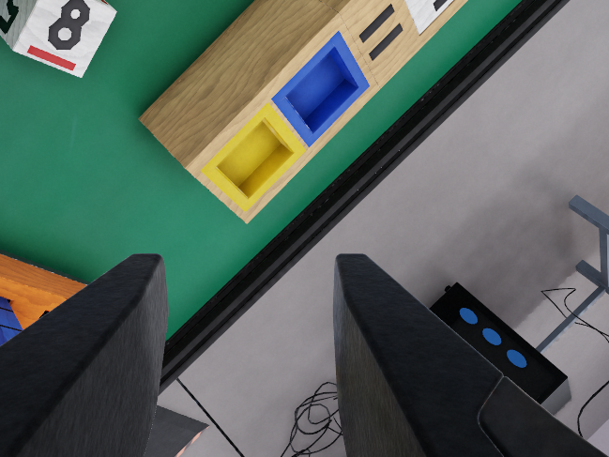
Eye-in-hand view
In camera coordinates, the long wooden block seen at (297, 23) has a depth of 12.6 inches.
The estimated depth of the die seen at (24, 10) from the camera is 9.9 inches.
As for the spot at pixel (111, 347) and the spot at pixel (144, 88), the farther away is the spot at pixel (144, 88).
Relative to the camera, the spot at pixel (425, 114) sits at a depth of 18.3 inches.
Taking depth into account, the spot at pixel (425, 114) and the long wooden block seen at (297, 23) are 6.5 inches apart.
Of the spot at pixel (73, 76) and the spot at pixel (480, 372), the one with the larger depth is the spot at pixel (73, 76).
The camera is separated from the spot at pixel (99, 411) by 2.7 inches.
